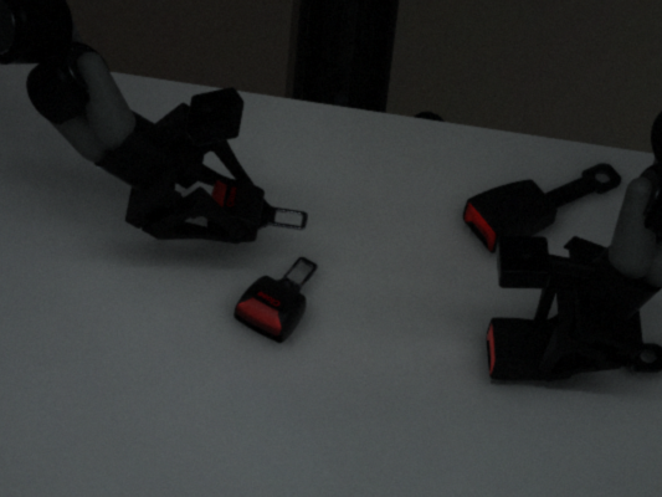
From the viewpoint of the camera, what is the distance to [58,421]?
269.0cm

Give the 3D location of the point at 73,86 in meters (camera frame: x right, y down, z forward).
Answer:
(-0.217, -0.137, 2.663)

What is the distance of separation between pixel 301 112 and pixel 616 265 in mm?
419

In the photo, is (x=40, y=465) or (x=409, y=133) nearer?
(x=40, y=465)

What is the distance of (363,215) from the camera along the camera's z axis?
2.852 metres

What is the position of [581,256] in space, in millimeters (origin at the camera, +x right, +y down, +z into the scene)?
(214, 7, 2692)

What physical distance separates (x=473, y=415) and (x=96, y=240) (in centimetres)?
37.7

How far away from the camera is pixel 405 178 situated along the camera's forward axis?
2.882 m

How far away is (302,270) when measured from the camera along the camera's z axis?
280.9cm

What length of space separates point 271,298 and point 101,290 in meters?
0.155

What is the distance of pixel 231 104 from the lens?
2.650 m

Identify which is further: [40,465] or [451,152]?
[451,152]

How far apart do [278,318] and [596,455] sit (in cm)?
29.9

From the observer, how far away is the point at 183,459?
2674 mm

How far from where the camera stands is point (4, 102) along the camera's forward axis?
290.8 cm

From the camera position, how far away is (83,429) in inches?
105.77
